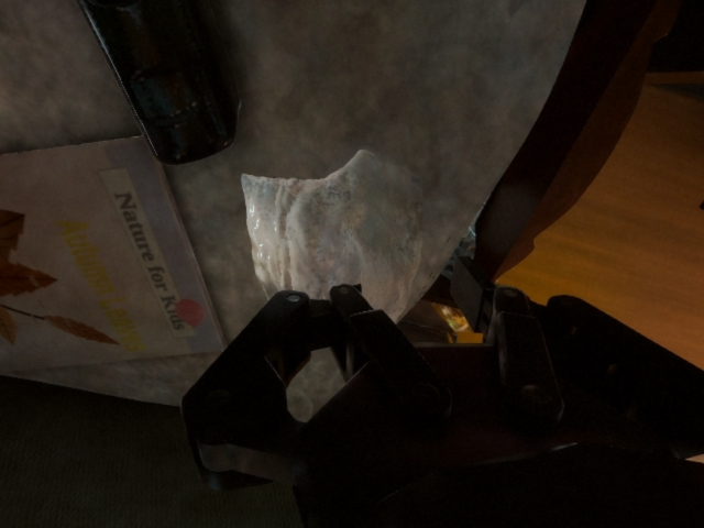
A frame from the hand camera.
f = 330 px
Query: What depth would a depth sensor at the camera report for pixel x=537, y=261 (m)? Roughly is fine. Format: JSON
Result: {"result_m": 0.84}
Query: What depth would a depth sensor at the camera report for pixel x=556, y=197 (m)? Roughly is fine. Format: JSON
Result: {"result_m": 0.34}
Query: What depth would a depth sensor at the camera report for pixel x=464, y=364 (m)? Roughly is fine. Format: JSON
Result: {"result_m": 0.09}
Query: What depth would a depth sensor at the camera report for pixel x=697, y=325 (m)? Roughly is fine. Format: JSON
Result: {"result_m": 0.94}
Query: What depth would a depth sensor at the camera report for pixel x=86, y=85 (m)? Roughly is fine. Format: JSON
Result: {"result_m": 0.16}
Query: What depth would a depth sensor at the camera report for pixel x=340, y=167 (m)? Roughly is fine. Format: JSON
Result: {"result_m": 0.18}
